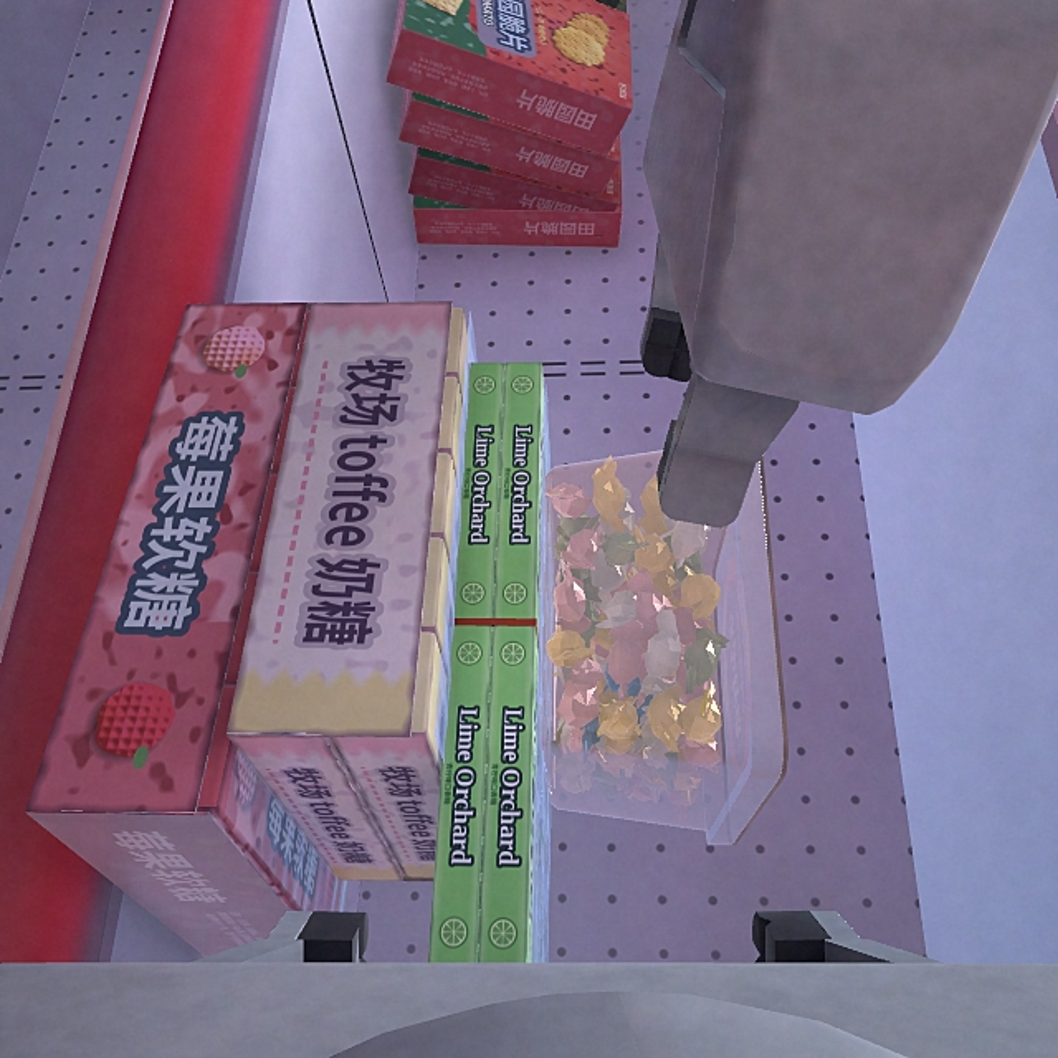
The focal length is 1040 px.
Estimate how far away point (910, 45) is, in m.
0.144
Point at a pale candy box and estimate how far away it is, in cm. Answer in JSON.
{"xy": [339, 721], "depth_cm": 21.3}
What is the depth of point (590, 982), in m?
0.131
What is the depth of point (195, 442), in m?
0.266
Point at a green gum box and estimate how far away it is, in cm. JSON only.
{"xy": [505, 713], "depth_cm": 23.2}
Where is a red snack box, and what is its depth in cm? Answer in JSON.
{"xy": [435, 174], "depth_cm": 65.4}
